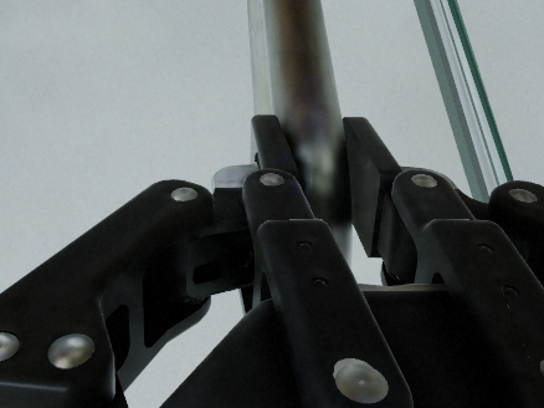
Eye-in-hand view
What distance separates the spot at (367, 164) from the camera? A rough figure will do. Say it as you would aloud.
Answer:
Fifteen centimetres
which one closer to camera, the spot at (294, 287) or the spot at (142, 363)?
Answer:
The spot at (294, 287)
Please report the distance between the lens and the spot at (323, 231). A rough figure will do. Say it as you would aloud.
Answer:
Eleven centimetres
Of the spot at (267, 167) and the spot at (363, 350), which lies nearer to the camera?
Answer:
The spot at (363, 350)
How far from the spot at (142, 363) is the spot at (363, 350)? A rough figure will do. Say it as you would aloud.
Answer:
Five centimetres
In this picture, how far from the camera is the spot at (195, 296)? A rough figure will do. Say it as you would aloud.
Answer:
Thirteen centimetres
